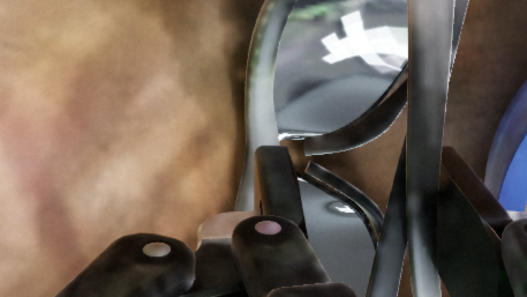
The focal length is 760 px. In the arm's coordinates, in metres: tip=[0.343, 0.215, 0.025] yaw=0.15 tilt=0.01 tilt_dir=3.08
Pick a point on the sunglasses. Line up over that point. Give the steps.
Sunglasses: at (398, 13)
Spot straight below the gripper: (334, 142)
Offset right in the image ≈ 0.011 m
Offset up in the image ≈ 0.036 m
Image right, in the arm's axes = (cos(yaw), sin(yaw)) = (cos(0.15), sin(0.15)) = (0.989, 0.149)
Image up, in the arm's axes = (-sin(yaw), cos(yaw)) = (-0.149, 0.989)
Move = offset right · image right + offset up · image up = 0.011 · (0.989, 0.149) + 0.036 · (-0.149, 0.989) = (0.006, 0.037) m
New position = tip + move = (0.343, 0.215) + (0.006, 0.037) = (0.349, 0.252) m
Length of the move = √(0.006² + 0.037²) = 0.037 m
Already lined up (within 0.02 m)? 0.037 ≥ 0.02, so no
